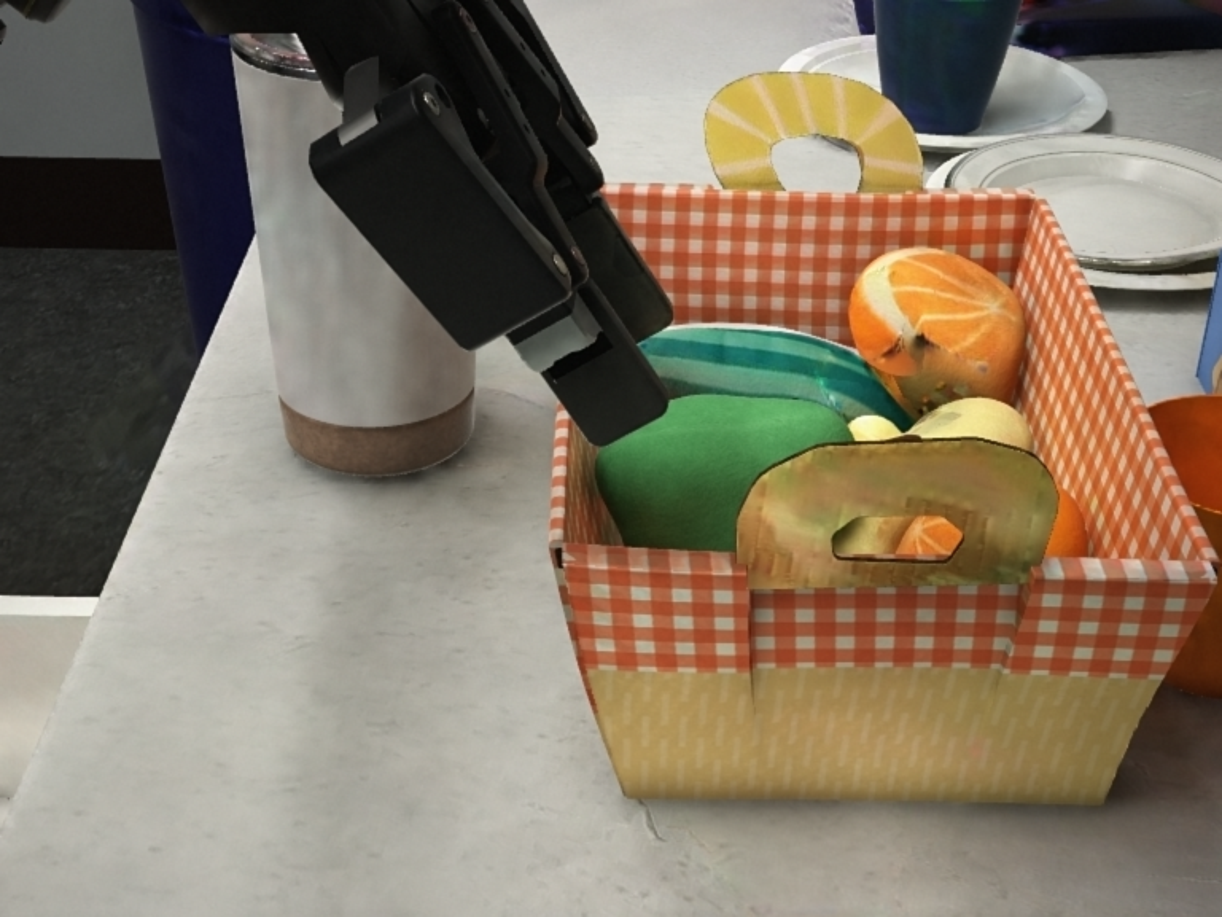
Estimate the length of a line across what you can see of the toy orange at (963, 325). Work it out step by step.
True size ≈ 6.2 cm
Opposite edges: (856, 344), (1024, 315)
Apparent size = sqrt((1024 - 856)^2 + (344 - 315)^2) = 170 px
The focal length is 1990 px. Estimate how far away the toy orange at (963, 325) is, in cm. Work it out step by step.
Depth = focal length * true size / apparent size = 1990 * 6.2 / 170 = 72.6 cm
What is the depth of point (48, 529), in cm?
233.5
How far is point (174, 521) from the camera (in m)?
0.721
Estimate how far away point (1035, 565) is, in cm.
52.2
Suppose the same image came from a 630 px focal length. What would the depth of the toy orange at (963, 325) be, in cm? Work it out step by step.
Depth = focal length * true size / apparent size = 630 * 6.2 / 170 = 23.0 cm
